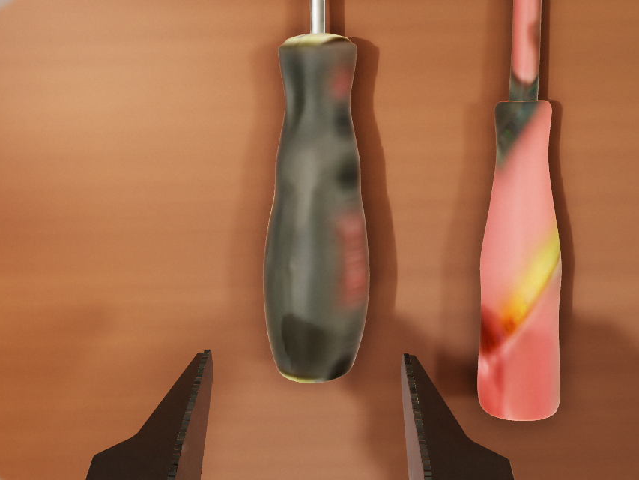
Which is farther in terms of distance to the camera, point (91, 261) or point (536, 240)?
point (91, 261)

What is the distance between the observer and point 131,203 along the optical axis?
201mm

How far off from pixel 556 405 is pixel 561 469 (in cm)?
3.4

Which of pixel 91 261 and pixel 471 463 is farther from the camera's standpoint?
pixel 91 261

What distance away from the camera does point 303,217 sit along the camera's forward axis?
0.587 feet

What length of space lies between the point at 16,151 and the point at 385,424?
115 mm

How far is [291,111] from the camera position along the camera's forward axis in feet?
0.591

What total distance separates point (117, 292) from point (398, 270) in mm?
71

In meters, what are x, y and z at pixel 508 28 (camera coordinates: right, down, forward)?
(0.044, -0.049, 0.190)

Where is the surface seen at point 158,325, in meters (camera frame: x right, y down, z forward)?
(-0.041, 0.022, 0.209)

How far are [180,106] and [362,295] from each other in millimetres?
62

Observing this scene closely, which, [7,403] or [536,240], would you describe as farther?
[7,403]

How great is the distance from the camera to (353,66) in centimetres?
18.1

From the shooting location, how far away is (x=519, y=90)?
0.182 meters

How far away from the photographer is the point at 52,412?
0.215m

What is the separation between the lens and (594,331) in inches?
8.16

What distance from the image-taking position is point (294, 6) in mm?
189
